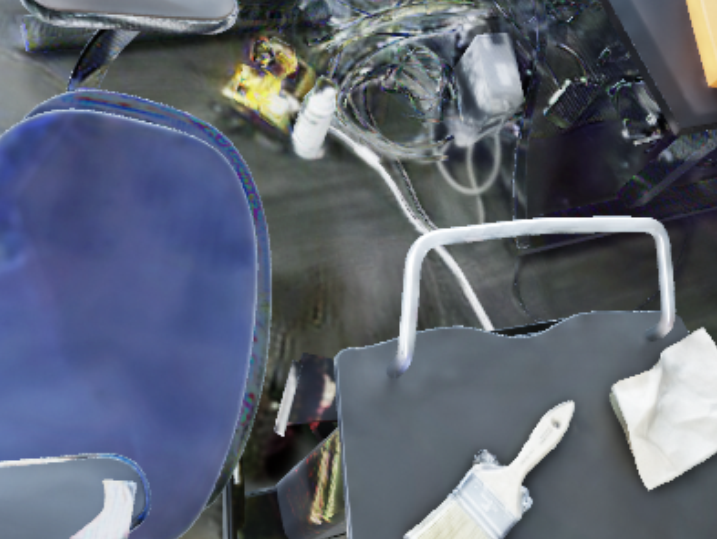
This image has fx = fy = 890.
The paint brush at (495, 494) and the office chair at (126, 368): distance, in centimetres? Just the number. -> 39.7
Pixel (571, 227) and the wrinkled beige sheet at (685, 412): distance, in centimetres? Just the number. -> 22.4
Pixel (188, 174) and pixel (22, 209): distance, in centimetres? Just the number. -> 18.2
Pixel (489, 439) and pixel (8, 174): distance, in centimetres? Just the number. -> 57.8
Pixel (46, 209) and pixel (176, 172): distance, in centimetres? Just the number. -> 14.6
depth of the wrinkled beige sheet at (685, 412)
Report lengths in centimetres. Just the number. -> 86.5
the depth at the office chair at (126, 368), in centimetres? Just the number. -> 92.0
